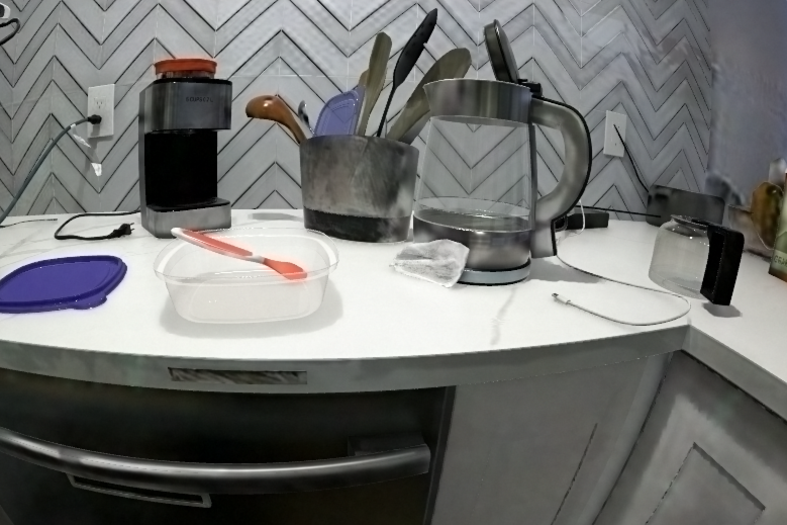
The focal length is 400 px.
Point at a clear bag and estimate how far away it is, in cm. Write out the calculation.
Location: (435, 257)
Endpoints: (422, 280), (435, 240)
Size in the image = sqrt((435 - 422)**2 + (280 - 240)**2) = 42 px
Actual size ~ 4.7 cm
Distance from the camera = focal length * actual size / size in the image = 400 * 4.7 / 42 = 44.8 cm
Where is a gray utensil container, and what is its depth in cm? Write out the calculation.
Location: (380, 195)
Endpoints: (348, 241), (361, 134)
Size in the image = sqrt((361 - 348)**2 + (241 - 134)**2) = 108 px
Actual size ~ 16.0 cm
Distance from the camera = focal length * actual size / size in the image = 400 * 16.0 / 108 = 59.3 cm
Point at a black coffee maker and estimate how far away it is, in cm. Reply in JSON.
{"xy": [180, 159], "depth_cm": 65.3}
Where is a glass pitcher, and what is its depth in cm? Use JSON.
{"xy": [466, 136], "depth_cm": 41.3}
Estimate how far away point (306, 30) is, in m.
0.761
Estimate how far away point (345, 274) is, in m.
0.456
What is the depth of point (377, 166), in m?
0.557
